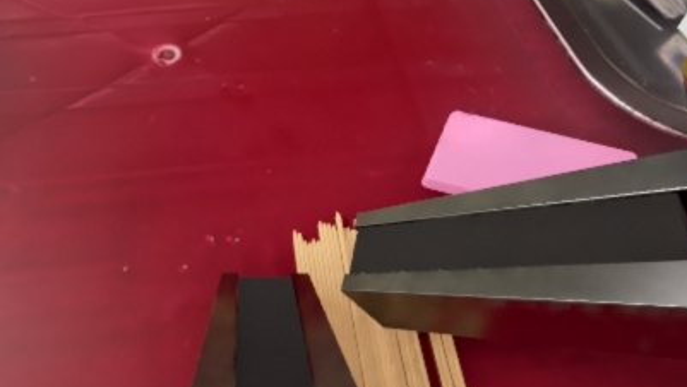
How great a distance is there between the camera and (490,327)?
126 millimetres

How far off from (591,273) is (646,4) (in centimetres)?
17.9

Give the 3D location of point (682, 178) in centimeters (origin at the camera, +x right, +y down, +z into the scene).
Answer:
(5.9, -0.4, 10.8)

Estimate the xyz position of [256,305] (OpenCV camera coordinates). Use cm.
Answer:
(-2.1, 2.5, 12.1)

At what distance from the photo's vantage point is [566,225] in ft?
0.38

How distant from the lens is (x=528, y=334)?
0.405 feet

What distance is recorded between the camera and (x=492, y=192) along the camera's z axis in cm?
12.7

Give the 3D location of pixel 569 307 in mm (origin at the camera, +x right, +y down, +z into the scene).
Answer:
(39, 20, 107)

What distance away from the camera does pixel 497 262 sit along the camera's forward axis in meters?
0.12

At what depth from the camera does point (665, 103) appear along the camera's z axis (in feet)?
0.58

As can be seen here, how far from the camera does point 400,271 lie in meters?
0.13

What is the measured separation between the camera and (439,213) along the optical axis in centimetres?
13.2

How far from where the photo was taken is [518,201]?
0.12 metres
